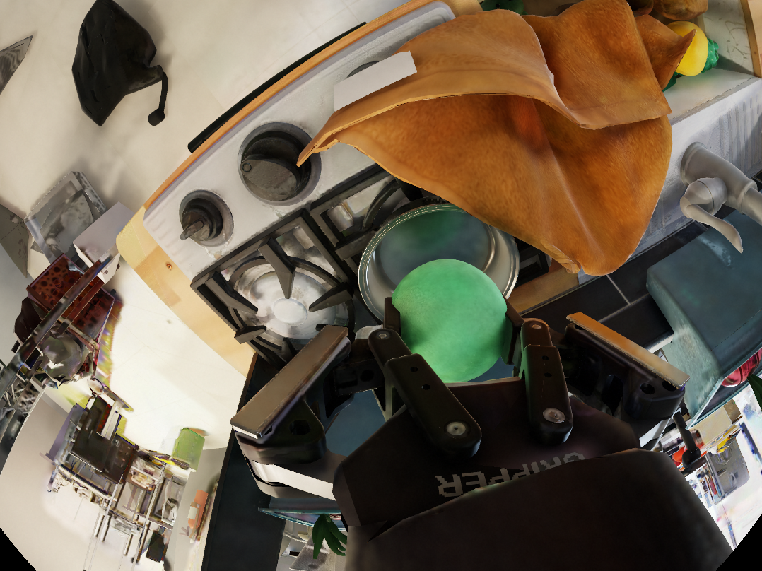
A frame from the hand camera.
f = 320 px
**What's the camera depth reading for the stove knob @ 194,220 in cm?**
21.2 cm

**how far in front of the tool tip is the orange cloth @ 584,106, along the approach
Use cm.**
2.5 cm

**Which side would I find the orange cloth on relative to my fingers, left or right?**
Right

